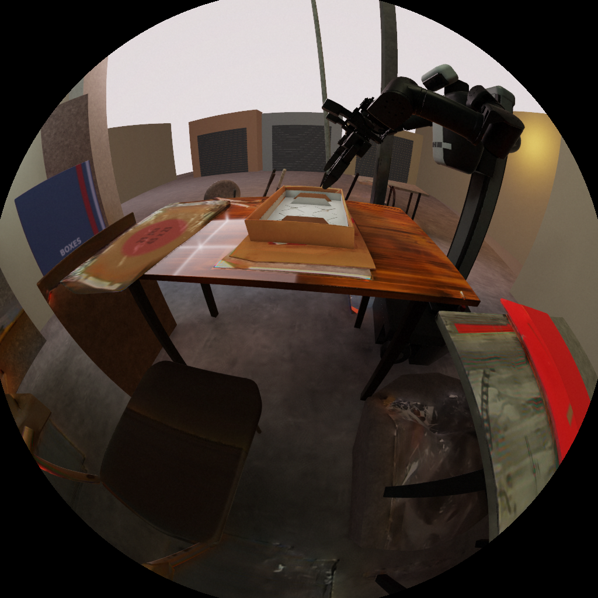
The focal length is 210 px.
### the depth at the chair at column 191, row 461?
0.367 metres

### If I'm looking through this camera, how far away is the flat greyish-white slab at column 309, row 268?
0.440 metres

### Estimate how far from the lens the flat brown cardboard sheet at column 260, row 253 is.
0.480 metres

### How far into the scene is the open cardboard box at column 317, row 235, counting from the camera?
0.494 metres

### Can you tell how far the red board at column 532, row 327 is from the camera?
0.298 metres

### Tell me the distance from the viewpoint to the point at column 448, row 119.
0.246 metres

### Is the point at column 227, row 407 more remote from the camera than the point at column 166, row 364?
No

